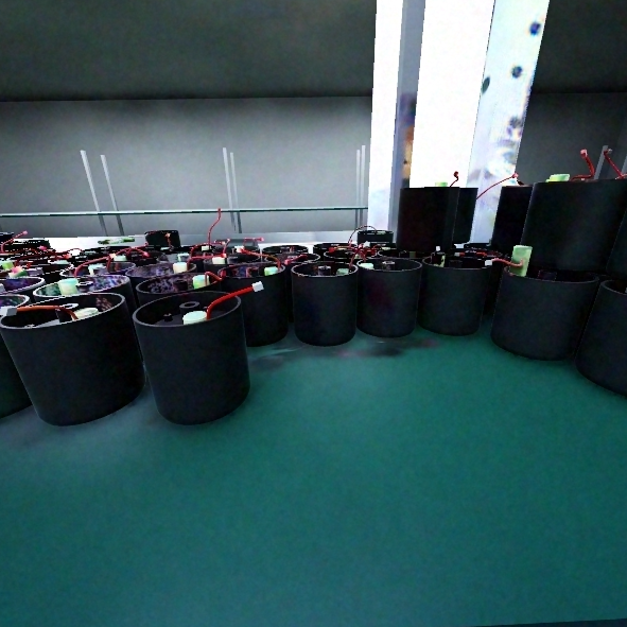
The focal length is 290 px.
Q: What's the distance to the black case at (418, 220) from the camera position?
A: That's 36.6 centimeters.
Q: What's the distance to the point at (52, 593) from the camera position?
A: That's 12.6 centimeters.
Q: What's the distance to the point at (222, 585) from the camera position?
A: That's 12.7 centimeters.
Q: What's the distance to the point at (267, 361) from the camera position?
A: That's 29.7 centimeters.
